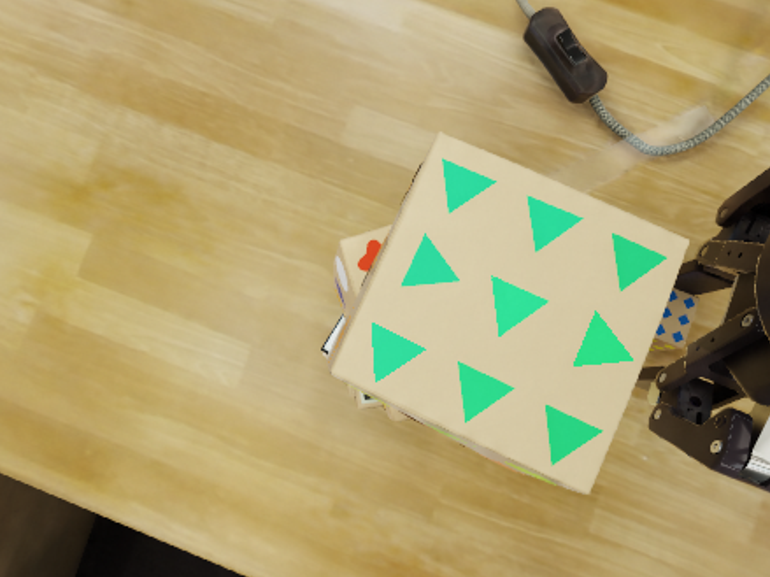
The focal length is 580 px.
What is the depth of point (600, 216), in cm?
11.6
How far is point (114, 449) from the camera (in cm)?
33.4
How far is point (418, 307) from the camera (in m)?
0.115
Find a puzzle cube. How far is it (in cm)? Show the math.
Location: (507, 365)
Opposite edges: (375, 256), (640, 372)
Size in pixels = √((640 − 375)² + (372 − 256)²) = 289 px
Actual size ≈ 5.6 cm
Depth = focal length × actual size ÷ size in pixels = 580 × 5.6 ÷ 289 = 11.2 cm
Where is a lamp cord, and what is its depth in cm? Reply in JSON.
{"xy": [735, 113], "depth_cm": 33.5}
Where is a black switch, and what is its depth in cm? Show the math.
Location: (548, 48)
Opposite edges: (533, 14), (594, 96)
Size in pixels = √((594 − 533)² + (96 − 14)²) = 102 px
Actual size ≈ 6.1 cm
Depth = focal length × actual size ÷ size in pixels = 580 × 6.1 ÷ 102 = 34.7 cm
